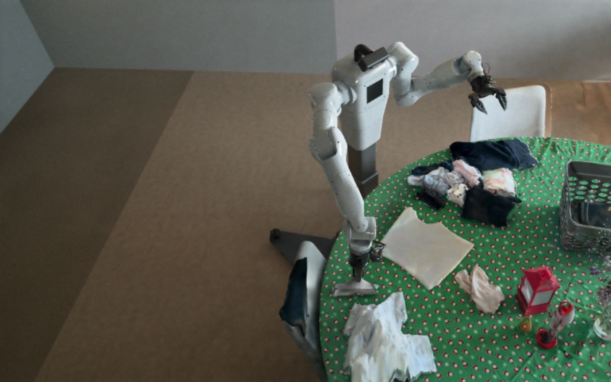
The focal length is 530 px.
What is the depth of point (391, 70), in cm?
212.2
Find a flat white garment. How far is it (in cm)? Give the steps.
Pixel: (425, 252)
Opposite edges: (393, 224), (453, 269)
Span in pixels = sqrt((453 - 393)^2 + (269 - 224)^2) = 75 px
Real span: about 30.1 cm
Depth = focal length * real span / span in pixels = 530 * 30.1 / 75 = 212.7 cm
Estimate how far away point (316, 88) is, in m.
2.024
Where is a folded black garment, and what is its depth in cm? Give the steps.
Pixel: (483, 210)
Opposite edges: (466, 197), (511, 218)
Span in pixels = sqrt((511 - 466)^2 + (218 - 197)^2) = 50 px
Real span: about 19.6 cm
Depth = focal length * real span / span in pixels = 530 * 19.6 / 50 = 207.8 cm
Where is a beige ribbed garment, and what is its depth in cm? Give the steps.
Pixel: (366, 289)
Opposite edges: (331, 287), (378, 285)
Span in pixels = sqrt((378 - 331)^2 + (287 - 285)^2) = 47 px
Real span: about 17.6 cm
Depth = focal length * real span / span in pixels = 530 * 17.6 / 47 = 198.5 cm
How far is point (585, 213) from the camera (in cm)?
199.2
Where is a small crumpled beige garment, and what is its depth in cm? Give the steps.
Pixel: (471, 282)
Opposite edges: (461, 270), (498, 308)
Span in pixels = sqrt((498 - 461)^2 + (308 - 270)^2) = 53 px
Real span: about 18.4 cm
Depth = focal length * real span / span in pixels = 530 * 18.4 / 53 = 184.0 cm
